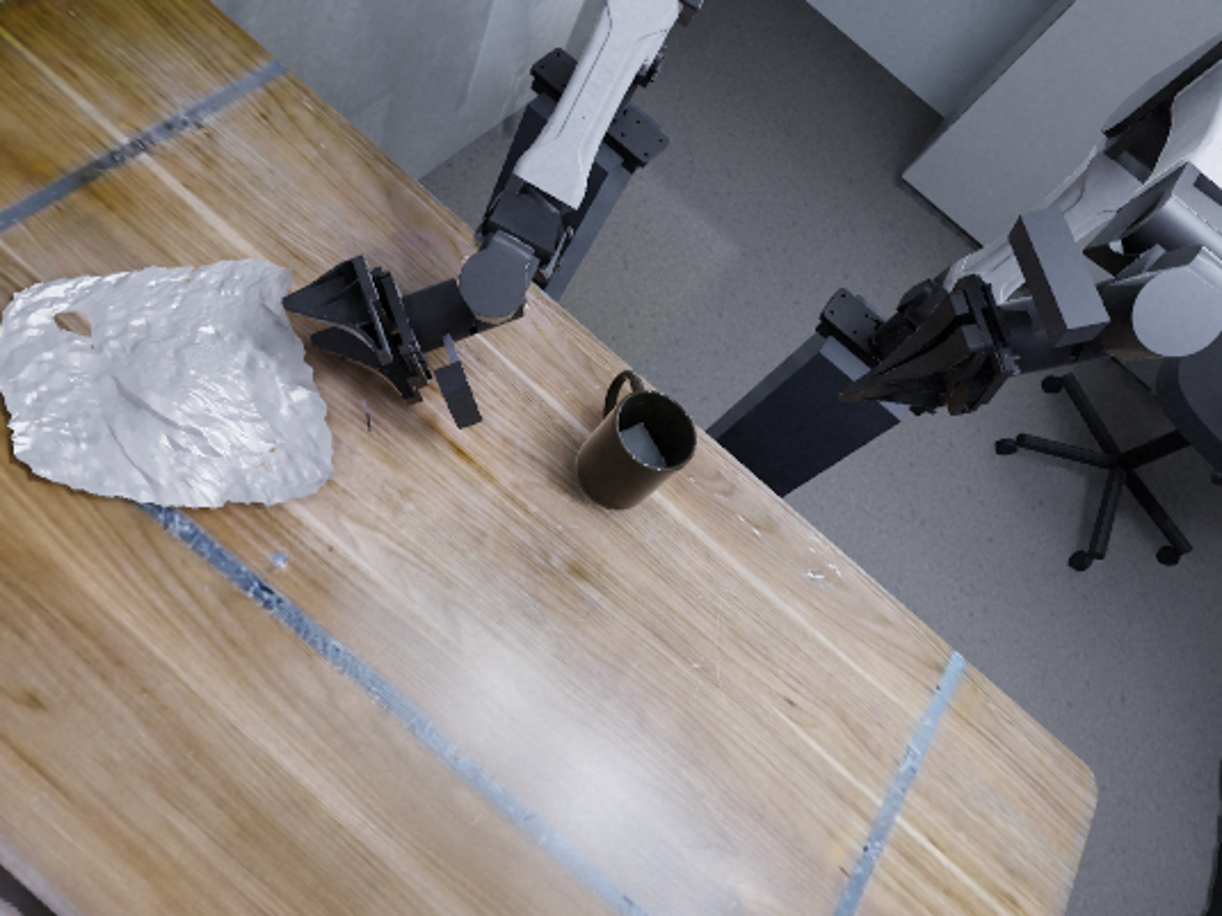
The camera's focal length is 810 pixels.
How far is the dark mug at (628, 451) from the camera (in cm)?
82.9
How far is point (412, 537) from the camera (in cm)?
77.5
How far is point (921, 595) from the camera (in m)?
2.041
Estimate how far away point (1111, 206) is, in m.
0.792
